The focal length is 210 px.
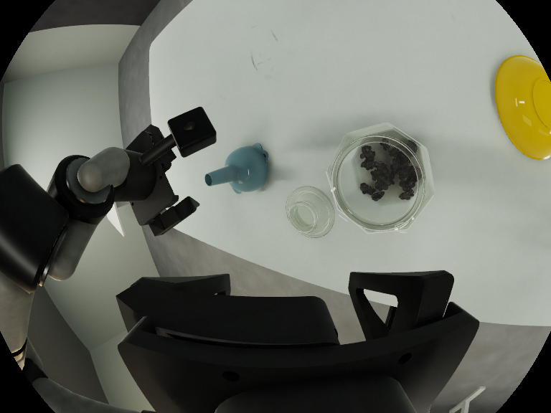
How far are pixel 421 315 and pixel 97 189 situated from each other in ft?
0.665

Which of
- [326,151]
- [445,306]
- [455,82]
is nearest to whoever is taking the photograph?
[445,306]

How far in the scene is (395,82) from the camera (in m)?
0.225

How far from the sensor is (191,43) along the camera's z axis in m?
0.426

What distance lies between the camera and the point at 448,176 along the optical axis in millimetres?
221

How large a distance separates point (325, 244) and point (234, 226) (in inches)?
9.88

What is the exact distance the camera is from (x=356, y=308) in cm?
11.9

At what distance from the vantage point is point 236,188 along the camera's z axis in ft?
1.372

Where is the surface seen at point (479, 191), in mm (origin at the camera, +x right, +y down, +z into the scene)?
(291, -21, 195)

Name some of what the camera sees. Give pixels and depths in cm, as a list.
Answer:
- clear jar lid (313,211): 32.5 cm
- blue funnel (253,175): 39.4 cm

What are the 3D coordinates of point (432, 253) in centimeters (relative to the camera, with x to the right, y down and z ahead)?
(25.4, 7.6, 26.3)

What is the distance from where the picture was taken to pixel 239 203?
49.7 cm

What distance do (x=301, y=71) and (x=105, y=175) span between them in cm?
32.5

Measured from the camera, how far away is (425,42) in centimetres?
17.2

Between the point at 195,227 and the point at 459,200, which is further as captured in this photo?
the point at 195,227

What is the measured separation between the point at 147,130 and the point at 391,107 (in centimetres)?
33.7

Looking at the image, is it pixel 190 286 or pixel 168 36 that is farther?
pixel 168 36

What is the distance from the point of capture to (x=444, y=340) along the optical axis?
33 millimetres
